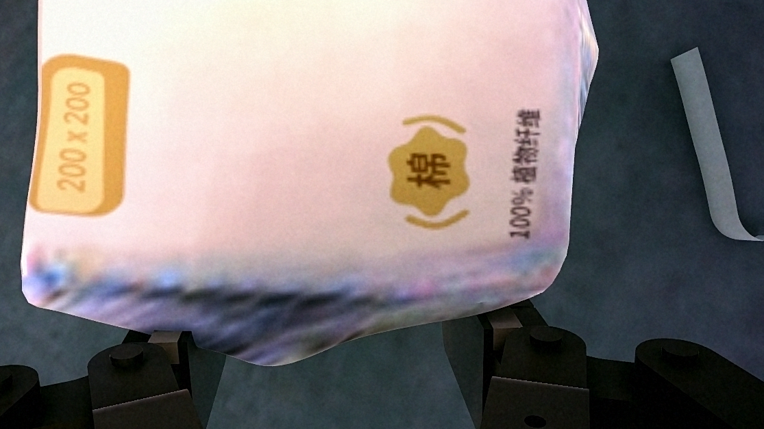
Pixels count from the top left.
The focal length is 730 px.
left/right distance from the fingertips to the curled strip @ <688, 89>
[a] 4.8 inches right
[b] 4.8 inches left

a

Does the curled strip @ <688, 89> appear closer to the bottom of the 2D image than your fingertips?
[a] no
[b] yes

a

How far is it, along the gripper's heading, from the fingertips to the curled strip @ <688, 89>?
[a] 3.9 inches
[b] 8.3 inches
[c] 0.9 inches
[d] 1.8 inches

a

